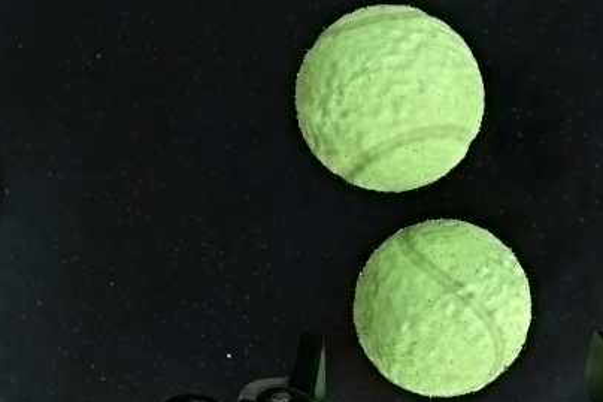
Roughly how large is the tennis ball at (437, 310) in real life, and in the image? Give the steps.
Real size ≈ 6.5 cm
Edges: (368, 358), (516, 257)
Apparent size = sqrt((516 - 368)^2 + (358 - 257)^2) = 179 px
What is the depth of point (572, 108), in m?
0.20
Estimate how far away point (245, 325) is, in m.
0.25
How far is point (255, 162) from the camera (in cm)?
23.7
